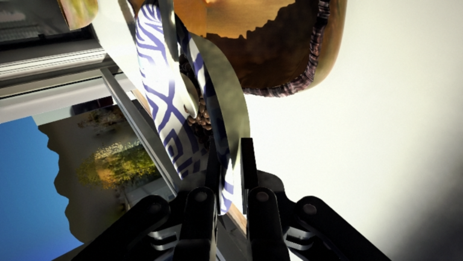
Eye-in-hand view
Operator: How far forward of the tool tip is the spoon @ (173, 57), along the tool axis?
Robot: 0.6 in
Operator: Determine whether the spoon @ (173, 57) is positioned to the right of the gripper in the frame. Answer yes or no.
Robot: no
